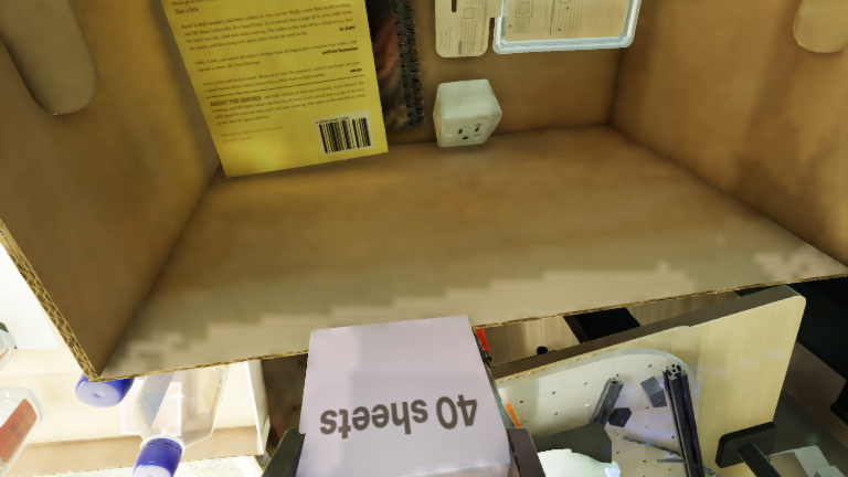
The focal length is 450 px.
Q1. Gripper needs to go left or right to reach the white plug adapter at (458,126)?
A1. Right

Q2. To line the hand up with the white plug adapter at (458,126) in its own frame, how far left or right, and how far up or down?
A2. 3.5 cm to the right, then 13.0 cm up

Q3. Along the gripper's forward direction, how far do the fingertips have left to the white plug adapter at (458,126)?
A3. 25.4 cm

